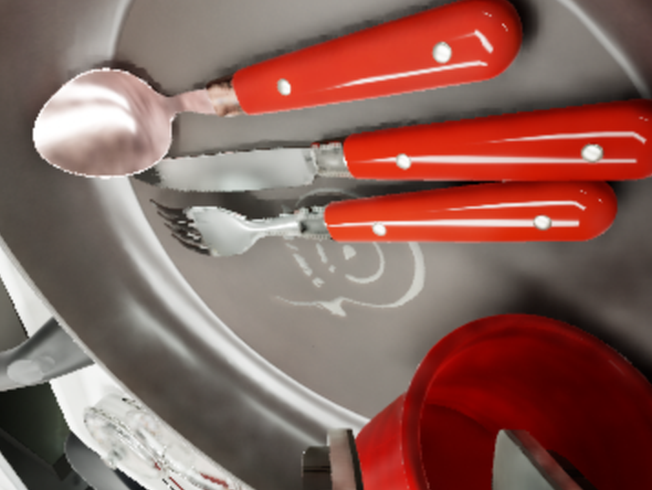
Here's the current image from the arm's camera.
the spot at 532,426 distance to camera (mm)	231
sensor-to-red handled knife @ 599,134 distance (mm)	147
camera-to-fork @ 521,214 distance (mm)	169
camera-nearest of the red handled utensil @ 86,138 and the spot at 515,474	spot at 515,474
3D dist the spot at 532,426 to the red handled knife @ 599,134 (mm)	128
